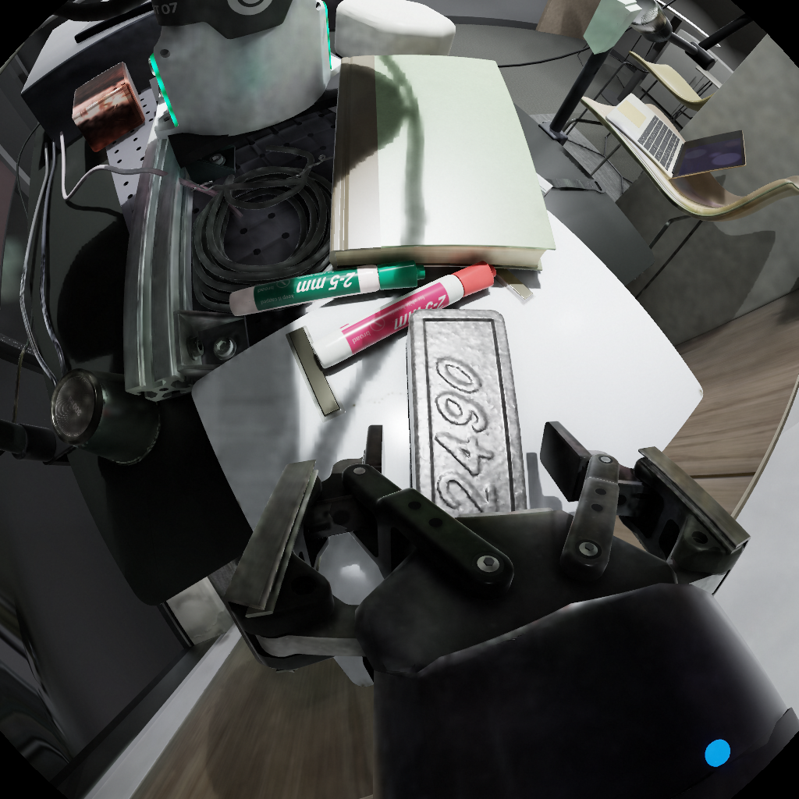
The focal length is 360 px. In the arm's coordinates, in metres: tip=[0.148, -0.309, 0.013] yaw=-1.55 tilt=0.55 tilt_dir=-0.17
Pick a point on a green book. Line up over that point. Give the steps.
Green book: at (408, 156)
Going straight down, the gripper lands at: (455, 432)
Gap right in the image ≈ -0.024 m
Gap up in the image ≈ 0.177 m
Image right, in the arm's axes = (cos(yaw), sin(yaw)) = (cos(-1.55), sin(-1.55)) = (0.021, -1.000)
Image up, in the arm's axes = (-sin(yaw), cos(yaw)) = (1.000, 0.021)
Move = gap right * image right + gap up * image up = -0.024 * (0.021, -1.000) + 0.177 * (1.000, 0.021) = (0.176, 0.028) m
New position = tip + move = (0.148, -0.309) + (0.176, 0.028) = (0.324, -0.281) m
Distance to move = sqrt(0.176^2 + 0.028^2) = 0.178 m
Already lined up (within 0.02 m)? 0.178 >= 0.02, so no
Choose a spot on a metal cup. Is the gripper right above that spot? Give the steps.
Metal cup: at (121, 427)
Going straight down, the gripper lands at: (455, 432)
Gap right in the image ≈ -0.203 m
Gap up in the image ≈ 0.000 m
Image right, in the arm's axes = (cos(yaw), sin(yaw)) = (cos(-1.55), sin(-1.55)) = (0.021, -1.000)
Image up, in the arm's axes = (-sin(yaw), cos(yaw)) = (1.000, 0.021)
Move = gap right * image right + gap up * image up = -0.203 * (0.021, -1.000) + 0.000 * (1.000, 0.021) = (-0.004, 0.203) m
New position = tip + move = (0.148, -0.309) + (-0.004, 0.203) = (0.144, -0.106) m
Distance to move = sqrt((-0.004)^2 + 0.203^2) = 0.203 m
Lined up (within 0.02 m)? 0.203 >= 0.02, so no
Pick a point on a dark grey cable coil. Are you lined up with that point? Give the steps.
Dark grey cable coil: at (302, 180)
Going straight down, the gripper lands at: (455, 432)
Gap right in the image ≈ -0.099 m
Gap up in the image ≈ 0.192 m
Image right, in the arm's axes = (cos(yaw), sin(yaw)) = (cos(-1.55), sin(-1.55)) = (0.021, -1.000)
Image up, in the arm's axes = (-sin(yaw), cos(yaw)) = (1.000, 0.021)
Move = gap right * image right + gap up * image up = -0.099 * (0.021, -1.000) + 0.192 * (1.000, 0.021) = (0.190, 0.103) m
New position = tip + move = (0.148, -0.309) + (0.190, 0.103) = (0.338, -0.206) m
Distance to move = sqrt(0.190^2 + 0.103^2) = 0.216 m
Lined up (within 0.02 m)? 0.216 >= 0.02, so no
